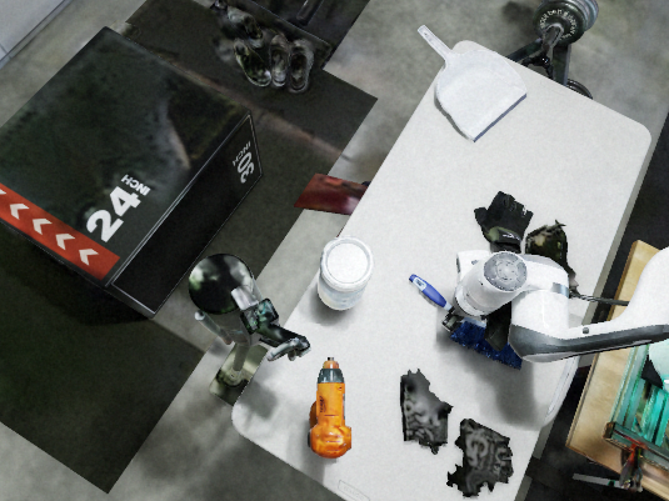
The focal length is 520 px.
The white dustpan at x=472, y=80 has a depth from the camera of 1.4 m.
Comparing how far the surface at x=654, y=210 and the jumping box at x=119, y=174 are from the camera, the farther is the surface at x=654, y=210.
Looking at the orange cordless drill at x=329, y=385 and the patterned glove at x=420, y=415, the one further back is the patterned glove.
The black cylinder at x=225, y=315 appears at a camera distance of 0.9 m.
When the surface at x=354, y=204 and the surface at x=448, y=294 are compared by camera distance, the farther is the surface at x=354, y=204.
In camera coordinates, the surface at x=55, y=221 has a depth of 1.6 m.
